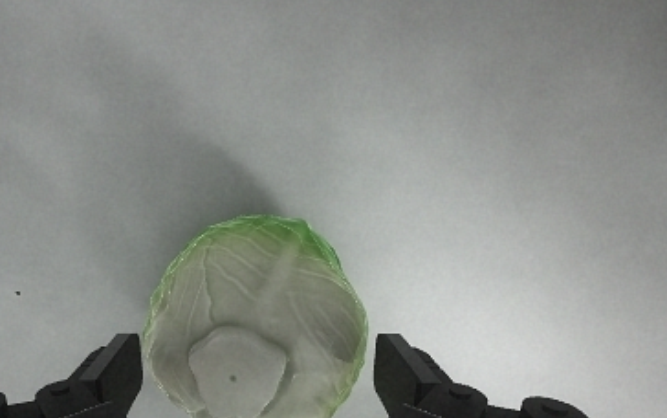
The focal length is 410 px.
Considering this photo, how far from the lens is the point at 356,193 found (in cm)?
24.3

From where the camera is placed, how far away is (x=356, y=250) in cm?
24.7

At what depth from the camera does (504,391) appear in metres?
0.276

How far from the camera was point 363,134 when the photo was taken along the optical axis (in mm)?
241

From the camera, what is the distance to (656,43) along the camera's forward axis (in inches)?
10.52

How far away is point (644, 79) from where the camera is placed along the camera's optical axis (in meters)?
0.268

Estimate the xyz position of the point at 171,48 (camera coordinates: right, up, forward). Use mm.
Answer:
(-90, 80, 215)

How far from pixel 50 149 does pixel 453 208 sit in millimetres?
227

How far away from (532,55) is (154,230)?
21.5 centimetres

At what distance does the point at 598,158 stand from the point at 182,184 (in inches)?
8.79

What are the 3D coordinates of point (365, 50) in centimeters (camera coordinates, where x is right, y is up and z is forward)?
(0.6, 7.5, 23.7)

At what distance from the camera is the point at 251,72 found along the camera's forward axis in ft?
0.740

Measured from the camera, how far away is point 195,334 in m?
0.130

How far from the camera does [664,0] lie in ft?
0.870

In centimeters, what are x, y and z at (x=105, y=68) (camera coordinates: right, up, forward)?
(-12.5, 7.2, 20.9)
